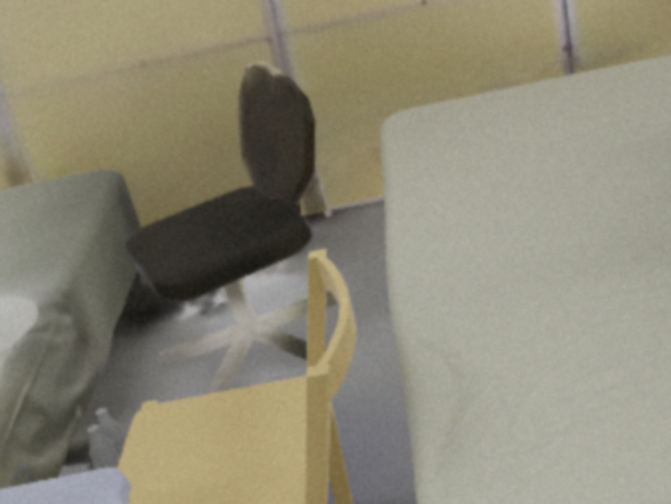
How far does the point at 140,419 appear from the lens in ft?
7.19

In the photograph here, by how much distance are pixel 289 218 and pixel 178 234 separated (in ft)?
1.10

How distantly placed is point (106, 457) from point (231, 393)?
0.53 metres

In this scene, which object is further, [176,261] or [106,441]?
[176,261]

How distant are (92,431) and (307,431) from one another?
989 millimetres

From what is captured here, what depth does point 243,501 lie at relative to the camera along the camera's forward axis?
6.133ft

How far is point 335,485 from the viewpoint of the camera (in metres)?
2.31

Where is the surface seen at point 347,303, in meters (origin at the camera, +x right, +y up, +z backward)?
(0.021, -0.094, -1.850)

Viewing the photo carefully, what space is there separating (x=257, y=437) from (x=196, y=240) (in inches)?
39.25

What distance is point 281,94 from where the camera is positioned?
2.77 metres

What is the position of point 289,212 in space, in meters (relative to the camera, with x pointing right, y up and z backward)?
(-0.132, 0.114, -2.943)

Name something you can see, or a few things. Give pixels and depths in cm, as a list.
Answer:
- office chair (277, 110): 282.7 cm
- wooden chair (220, 473): 196.0 cm

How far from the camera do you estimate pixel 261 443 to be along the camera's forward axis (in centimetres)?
201.4

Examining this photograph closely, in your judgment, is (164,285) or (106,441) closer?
(106,441)

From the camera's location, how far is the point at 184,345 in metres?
3.13

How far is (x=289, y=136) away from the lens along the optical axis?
9.121 ft

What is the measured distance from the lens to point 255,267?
9.124 ft

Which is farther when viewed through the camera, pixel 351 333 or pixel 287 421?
pixel 287 421
